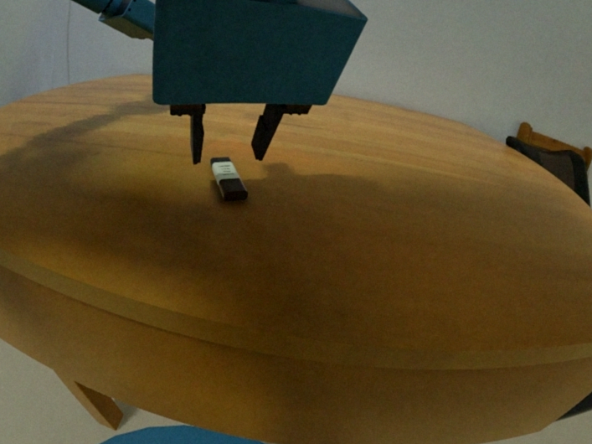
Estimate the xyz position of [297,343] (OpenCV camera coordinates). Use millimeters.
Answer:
(2, 77, 193)

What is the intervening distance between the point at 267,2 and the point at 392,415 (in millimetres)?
351

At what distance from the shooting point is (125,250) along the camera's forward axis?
0.224 m

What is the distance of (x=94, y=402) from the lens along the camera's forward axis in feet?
1.784

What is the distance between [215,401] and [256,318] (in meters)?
0.151

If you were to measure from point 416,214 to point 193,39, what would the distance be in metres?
0.281

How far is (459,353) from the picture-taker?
0.629 ft

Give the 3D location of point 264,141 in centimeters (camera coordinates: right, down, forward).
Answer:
(-2.9, -7.4, 28.7)

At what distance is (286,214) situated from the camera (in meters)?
0.301

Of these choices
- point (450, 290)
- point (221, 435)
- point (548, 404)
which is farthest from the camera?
point (221, 435)

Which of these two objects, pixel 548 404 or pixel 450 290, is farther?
pixel 548 404

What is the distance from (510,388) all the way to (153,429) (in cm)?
58.7

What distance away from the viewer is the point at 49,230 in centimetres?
22.0

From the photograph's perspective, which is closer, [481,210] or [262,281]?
[262,281]

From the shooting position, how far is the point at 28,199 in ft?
0.810

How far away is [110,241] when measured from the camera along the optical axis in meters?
0.227

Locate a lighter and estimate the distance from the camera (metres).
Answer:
(229, 186), 0.307 metres

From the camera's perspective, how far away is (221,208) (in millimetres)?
294
